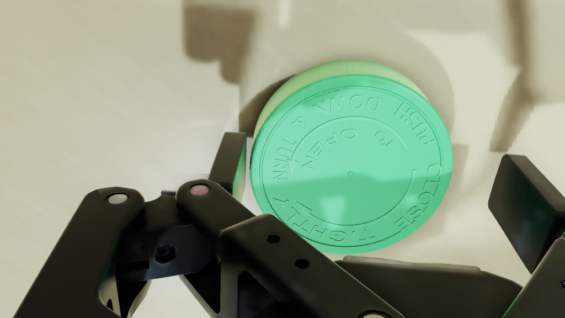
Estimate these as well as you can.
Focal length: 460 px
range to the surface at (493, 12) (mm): 151
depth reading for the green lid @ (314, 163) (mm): 156
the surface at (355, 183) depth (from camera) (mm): 159
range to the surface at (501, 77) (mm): 161
